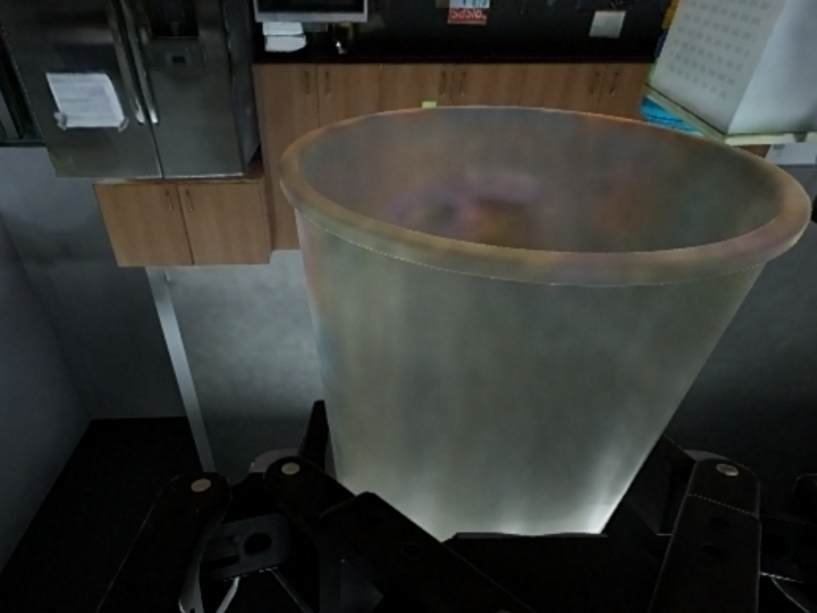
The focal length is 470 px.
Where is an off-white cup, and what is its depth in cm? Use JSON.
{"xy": [535, 292], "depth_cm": 6.4}
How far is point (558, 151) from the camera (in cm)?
13.4
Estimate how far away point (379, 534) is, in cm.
8.0
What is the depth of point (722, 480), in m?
0.102
